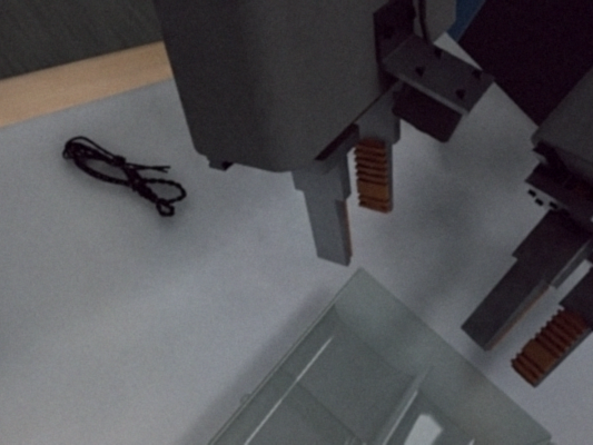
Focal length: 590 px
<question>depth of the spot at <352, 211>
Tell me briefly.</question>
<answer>The spot at <352, 211> sits 37.2 centimetres from the camera.</answer>
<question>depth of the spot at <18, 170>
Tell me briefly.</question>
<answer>The spot at <18, 170> sits 30.6 centimetres from the camera.</answer>
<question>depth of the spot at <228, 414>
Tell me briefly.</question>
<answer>The spot at <228, 414> sits 27.6 centimetres from the camera.</answer>
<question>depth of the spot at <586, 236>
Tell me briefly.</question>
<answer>The spot at <586, 236> sits 24.0 centimetres from the camera.</answer>
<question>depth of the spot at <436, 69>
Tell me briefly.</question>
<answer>The spot at <436, 69> sits 20.6 centimetres from the camera.</answer>
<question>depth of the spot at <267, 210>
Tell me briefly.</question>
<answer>The spot at <267, 210> sits 34.9 centimetres from the camera.</answer>
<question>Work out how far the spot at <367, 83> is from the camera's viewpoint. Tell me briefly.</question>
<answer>Measured from the camera, the spot at <367, 83> is 20.1 centimetres away.</answer>
